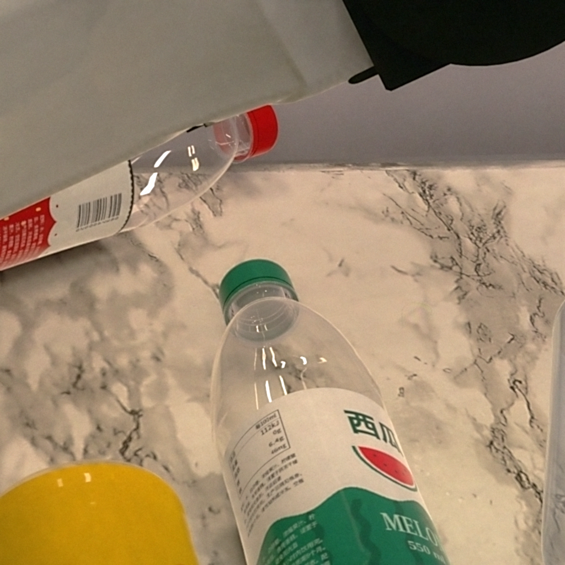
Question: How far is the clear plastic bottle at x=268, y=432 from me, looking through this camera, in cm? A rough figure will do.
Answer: The camera sees the clear plastic bottle at x=268, y=432 at a depth of 47cm.

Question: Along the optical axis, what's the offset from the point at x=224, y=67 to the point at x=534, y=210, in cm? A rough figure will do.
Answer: Behind the point at x=224, y=67, at a greater camera distance, sits the point at x=534, y=210, by 41cm.

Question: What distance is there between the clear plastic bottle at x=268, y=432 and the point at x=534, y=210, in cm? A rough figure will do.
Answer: The vector from the clear plastic bottle at x=268, y=432 to the point at x=534, y=210 has a length of 31cm.

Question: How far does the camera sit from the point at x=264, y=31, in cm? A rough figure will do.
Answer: The point at x=264, y=31 appears at a camera distance of 31cm.

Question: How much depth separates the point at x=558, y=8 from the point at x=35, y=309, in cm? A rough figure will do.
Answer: The camera's distance to the point at x=35, y=309 is greater than its distance to the point at x=558, y=8 by 30cm.

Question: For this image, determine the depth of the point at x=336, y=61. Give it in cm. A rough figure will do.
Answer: The point at x=336, y=61 sits 31cm from the camera.

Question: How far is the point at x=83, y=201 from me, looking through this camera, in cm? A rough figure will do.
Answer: The depth at the point at x=83, y=201 is 59cm.

